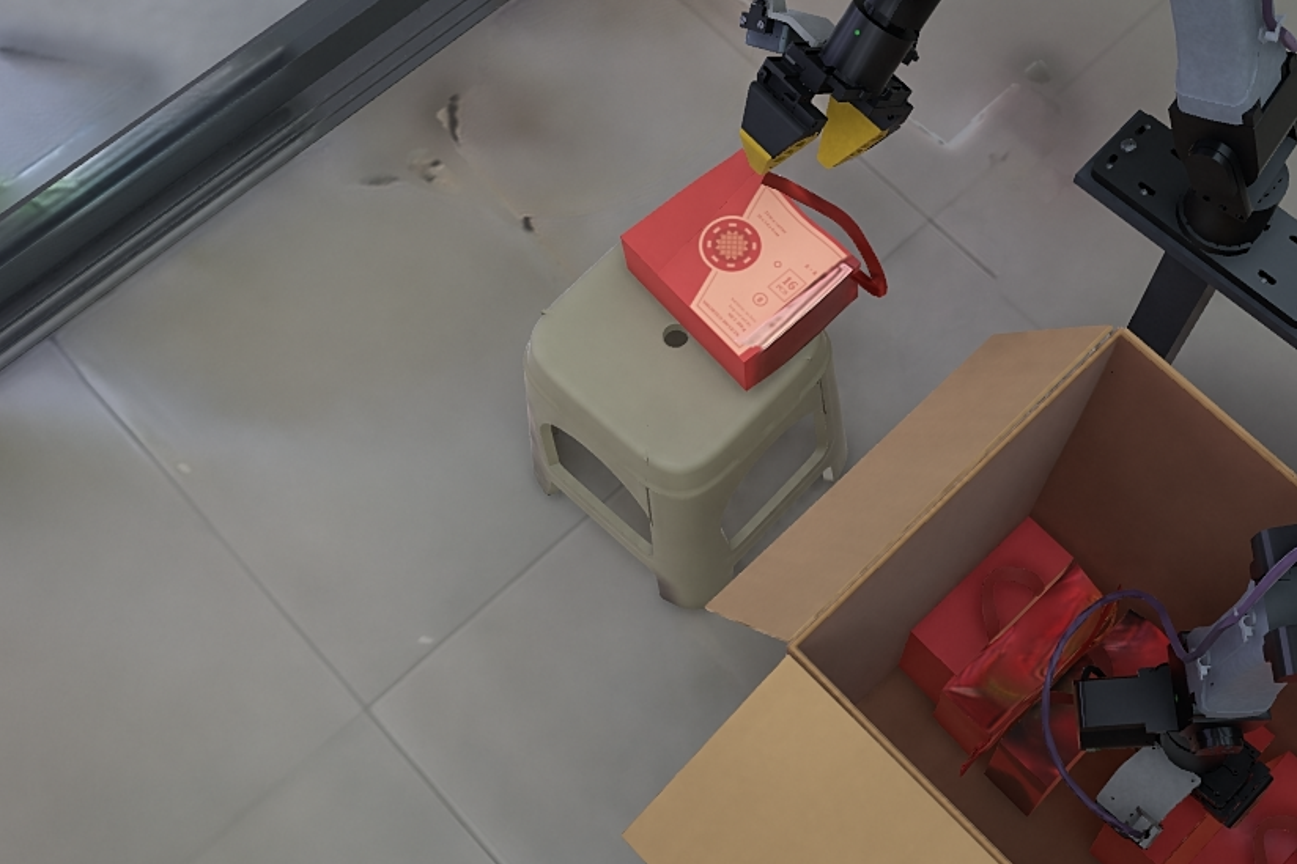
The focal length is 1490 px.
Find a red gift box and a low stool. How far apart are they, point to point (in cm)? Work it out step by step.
Red gift box: at (779, 260), depth: about 125.9 cm
Low stool: at (576, 347), depth: about 129.1 cm
Offset across the image: about 19.0 cm
Depth offset = 129.1 - 125.9 = 3.2 cm
Straight-line distance = sqrt(offset across the image^2 + depth offset^2) = sqrt(19.0^2 + 3.2^2) = 19.3 cm
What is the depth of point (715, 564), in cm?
142.7
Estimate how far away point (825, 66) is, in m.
1.119
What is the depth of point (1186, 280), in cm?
116.4
